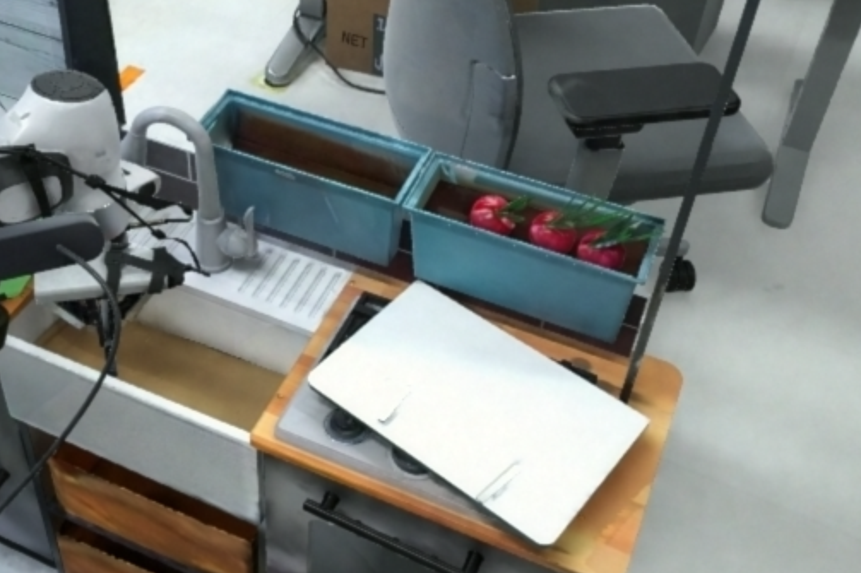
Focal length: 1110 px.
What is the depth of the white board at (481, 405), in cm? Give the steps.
Actual span ≈ 29.6 cm
Edge pixels: (366, 325), (599, 487)
Apparent span = sqrt((599 - 366)^2 + (487 - 325)^2) = 284 px
Distance from the camera = focal length * actual span / apparent span = 1110 * 29.6 / 284 = 115.7 cm
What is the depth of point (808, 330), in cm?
207.1
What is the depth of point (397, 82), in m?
1.691
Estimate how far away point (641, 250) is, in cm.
117.9
